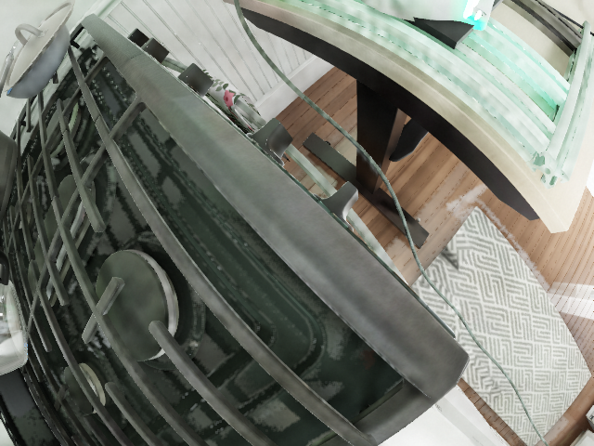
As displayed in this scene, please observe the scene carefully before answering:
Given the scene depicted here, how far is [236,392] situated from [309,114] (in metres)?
1.18

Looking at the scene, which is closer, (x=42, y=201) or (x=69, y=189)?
(x=69, y=189)

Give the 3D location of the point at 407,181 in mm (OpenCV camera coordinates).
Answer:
(473, -176, 1019)

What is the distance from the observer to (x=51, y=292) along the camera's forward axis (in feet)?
0.79

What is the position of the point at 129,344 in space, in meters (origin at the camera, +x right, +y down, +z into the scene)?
(-0.153, 0.110, 0.182)

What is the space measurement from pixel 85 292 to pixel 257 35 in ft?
3.03

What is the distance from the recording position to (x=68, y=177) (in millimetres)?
234

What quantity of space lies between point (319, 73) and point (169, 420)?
1354 mm

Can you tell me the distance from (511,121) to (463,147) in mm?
89

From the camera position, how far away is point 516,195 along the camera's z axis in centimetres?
22.1

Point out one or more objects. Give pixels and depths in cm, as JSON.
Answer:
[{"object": "stove grate", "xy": [121, 45], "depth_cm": 20.0}]

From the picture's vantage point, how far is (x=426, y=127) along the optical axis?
0.28 metres

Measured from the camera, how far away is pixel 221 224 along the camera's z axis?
18.6 cm

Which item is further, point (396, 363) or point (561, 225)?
point (561, 225)

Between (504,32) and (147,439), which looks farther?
(504,32)

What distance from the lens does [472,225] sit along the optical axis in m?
0.93

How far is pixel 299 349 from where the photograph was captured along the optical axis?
164mm

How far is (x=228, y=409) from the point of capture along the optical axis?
0.12 metres
